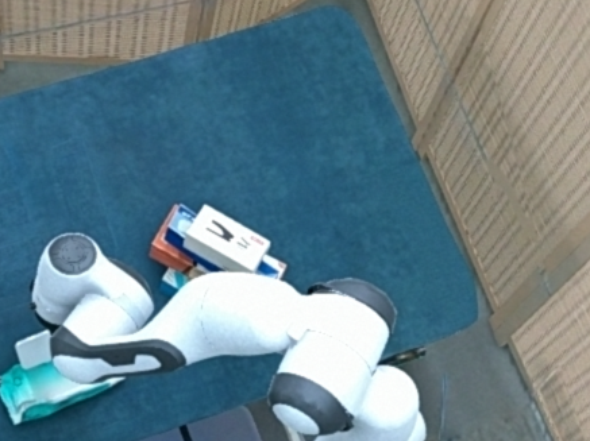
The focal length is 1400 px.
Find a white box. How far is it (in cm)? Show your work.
Position in the image: (239, 255)
Opposite edges: (191, 224), (259, 262)
Size in pixels = √((259 - 191)² + (262 - 224)²) = 78 px
Physical size ≈ 13.1 cm
Depth = focal length · physical size / size in pixels = 1400 · 13.1 / 78 = 235.1 cm
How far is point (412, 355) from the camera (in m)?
2.57
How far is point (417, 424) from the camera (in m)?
2.08
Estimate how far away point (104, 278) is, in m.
2.01
